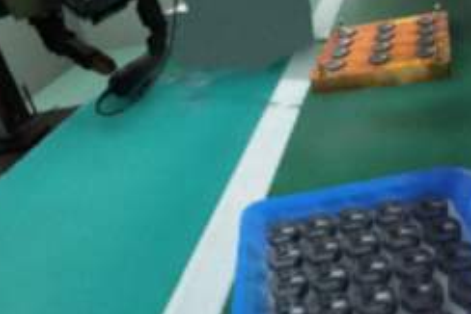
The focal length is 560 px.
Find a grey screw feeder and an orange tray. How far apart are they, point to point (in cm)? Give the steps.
Grey screw feeder: at (240, 4), depth ~ 71.8 cm
Orange tray: at (392, 72), depth ~ 60.2 cm
Offset across the image ~ 20.5 cm
Depth offset = 71.8 - 60.2 = 11.6 cm
Total distance = sqrt(offset across the image**2 + depth offset**2) = sqrt(20.5**2 + 11.6**2) = 23.6 cm
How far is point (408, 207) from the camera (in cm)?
39.2
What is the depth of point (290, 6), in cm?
76.8
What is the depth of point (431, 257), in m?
0.34
